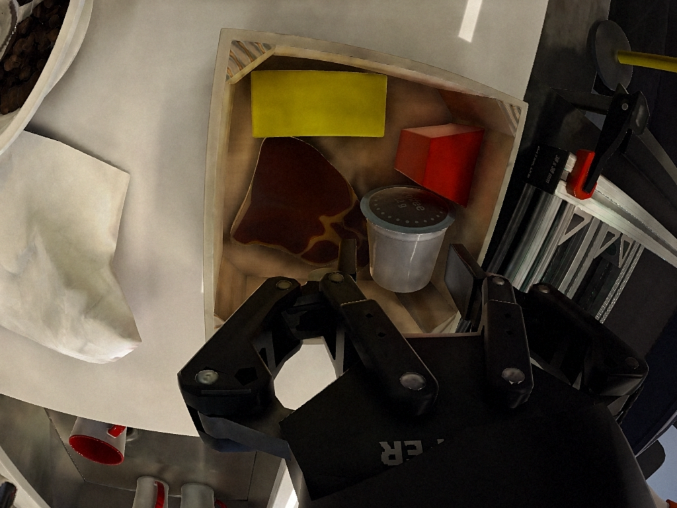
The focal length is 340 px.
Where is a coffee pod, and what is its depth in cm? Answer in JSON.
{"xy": [398, 244], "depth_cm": 16.5}
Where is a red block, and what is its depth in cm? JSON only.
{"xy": [436, 162], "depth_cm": 15.4}
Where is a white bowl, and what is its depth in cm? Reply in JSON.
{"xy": [12, 122], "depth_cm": 8.7}
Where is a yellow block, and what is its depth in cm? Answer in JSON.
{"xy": [289, 90], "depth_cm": 13.3}
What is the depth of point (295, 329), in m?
0.119
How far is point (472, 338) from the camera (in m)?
0.096
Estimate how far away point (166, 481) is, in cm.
58.2
